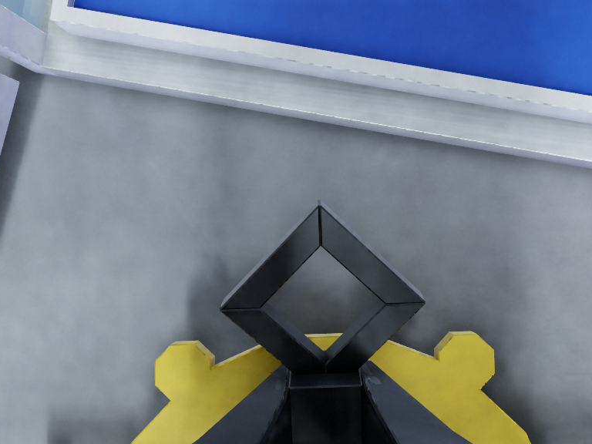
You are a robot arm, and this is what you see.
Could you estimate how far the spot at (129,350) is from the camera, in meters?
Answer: I'd say 0.178 meters.
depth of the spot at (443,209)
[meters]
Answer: Roughly 0.171 meters.
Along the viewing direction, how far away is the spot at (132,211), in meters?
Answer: Its depth is about 0.178 meters.
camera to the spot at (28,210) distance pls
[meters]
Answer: It's 0.180 meters away.
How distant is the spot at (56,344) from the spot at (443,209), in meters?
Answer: ~0.120 meters
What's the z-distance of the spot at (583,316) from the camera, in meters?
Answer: Looks like 0.169 meters.
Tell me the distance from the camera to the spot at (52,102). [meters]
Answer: The depth is 0.179 meters.
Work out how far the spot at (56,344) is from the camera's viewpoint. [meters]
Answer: The camera is 0.179 meters from the spot at (56,344).
